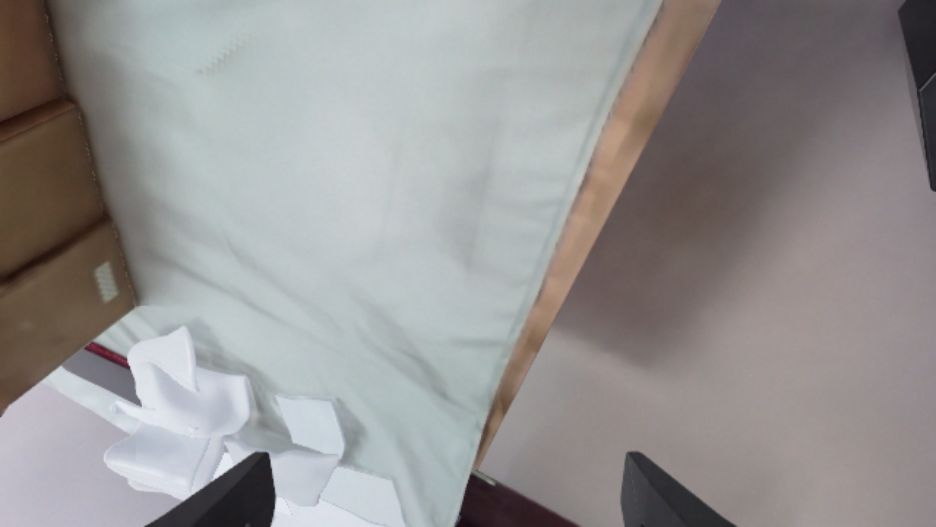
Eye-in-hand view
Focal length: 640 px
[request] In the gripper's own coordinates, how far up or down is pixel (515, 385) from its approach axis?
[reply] The up/down move of the end effector in its own frame that lines it up with pixel (515, 385) is 17.5 cm down.
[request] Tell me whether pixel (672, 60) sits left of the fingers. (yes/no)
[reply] No.
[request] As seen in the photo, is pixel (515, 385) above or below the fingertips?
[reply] Pixel (515, 385) appears above the fingertips in the photo.
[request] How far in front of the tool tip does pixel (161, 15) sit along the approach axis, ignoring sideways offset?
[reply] Counting only the direction the gripper points, pixel (161, 15) is ahead of the jaw tips by 32.1 cm.
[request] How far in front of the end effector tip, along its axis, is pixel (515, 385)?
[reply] The forward offset of pixel (515, 385) from the gripper's fingertips along the gripper's axis is 28.3 cm.
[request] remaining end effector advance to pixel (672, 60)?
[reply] Along the tool axis, pixel (672, 60) sits beyond the tool tip by 19.6 cm.
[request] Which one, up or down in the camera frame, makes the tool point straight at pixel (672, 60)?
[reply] As shown by the wrist cam, the gripper reaches pixel (672, 60) in aim by moving up.
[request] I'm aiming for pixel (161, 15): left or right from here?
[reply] In the photo, pixel (161, 15) is found to the left of the gripper.
